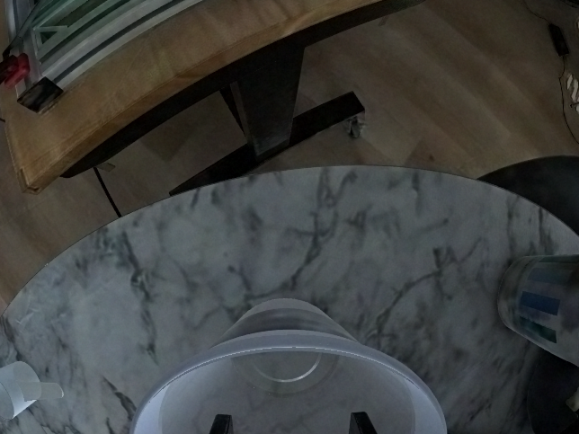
Tell me how far into the scene pixel (75, 128) sits, measured from the camera. I need it in millimeters. 249
Does the gap between the lens and the small plastic scoop at (13, 387) exceed 360 millimeters? (Y/N) N.
What is the depth value of pixel (541, 391) in millimeters? 198
Report the depth value at pixel (41, 10). I need it in millimeters. 214
Roughly how far is pixel (474, 321) from the small plastic scoop at (13, 387) in the actual scene in millimeters? 406
